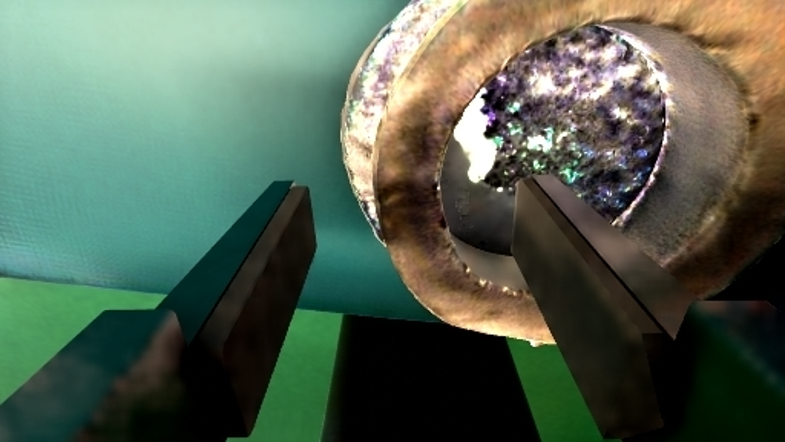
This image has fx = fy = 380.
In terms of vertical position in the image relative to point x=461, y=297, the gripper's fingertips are further up.
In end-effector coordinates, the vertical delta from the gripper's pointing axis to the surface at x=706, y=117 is 0.014 metres up.
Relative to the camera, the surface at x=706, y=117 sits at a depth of 0.091 metres.
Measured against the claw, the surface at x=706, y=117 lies right.
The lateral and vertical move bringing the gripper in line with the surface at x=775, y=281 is 0.096 metres to the right and 0.026 metres down.
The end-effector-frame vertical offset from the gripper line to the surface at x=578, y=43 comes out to 0.029 metres up.
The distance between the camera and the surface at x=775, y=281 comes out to 0.101 metres.
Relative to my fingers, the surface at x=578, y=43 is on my right.
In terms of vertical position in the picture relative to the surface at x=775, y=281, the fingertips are further up.
